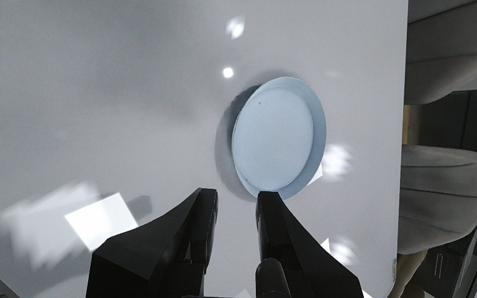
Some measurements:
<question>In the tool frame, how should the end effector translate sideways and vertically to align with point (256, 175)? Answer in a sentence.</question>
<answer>The sideways and vertical offset from the gripper's axis to point (256, 175) is 2.8 cm right and 4.4 cm down.</answer>
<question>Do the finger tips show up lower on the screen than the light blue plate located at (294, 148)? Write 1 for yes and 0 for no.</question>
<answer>1.</answer>
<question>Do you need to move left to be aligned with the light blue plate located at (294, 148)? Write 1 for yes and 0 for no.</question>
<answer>0</answer>
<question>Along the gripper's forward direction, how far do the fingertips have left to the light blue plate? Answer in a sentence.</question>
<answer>The approach-axis offset between the TCP and the light blue plate is 17.4 cm.</answer>
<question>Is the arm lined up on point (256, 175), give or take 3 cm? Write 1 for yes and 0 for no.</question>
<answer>0</answer>
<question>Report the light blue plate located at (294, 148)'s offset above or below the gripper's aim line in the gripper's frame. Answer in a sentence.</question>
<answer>The up/down move of the end effector in its own frame that lines it up with the light blue plate located at (294, 148) is 1.6 cm down.</answer>
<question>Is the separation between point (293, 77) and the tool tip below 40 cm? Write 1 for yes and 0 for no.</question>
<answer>1</answer>
